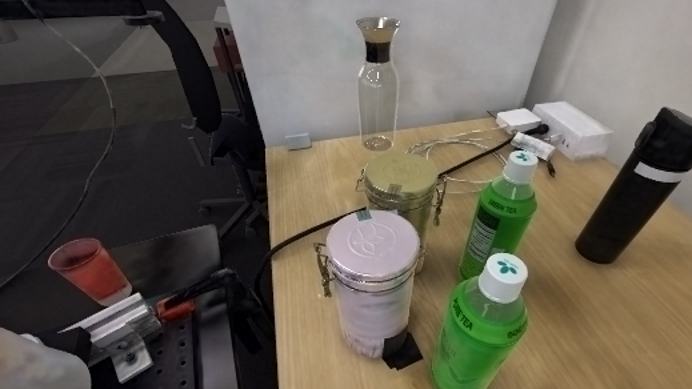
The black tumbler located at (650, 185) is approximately 6.6 cm in width.
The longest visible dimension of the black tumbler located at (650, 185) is 16.9 cm.
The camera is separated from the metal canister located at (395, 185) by 37.0 cm.
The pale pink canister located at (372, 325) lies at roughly 34.2 cm from the camera.
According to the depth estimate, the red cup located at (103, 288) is 42.1 cm from the camera.
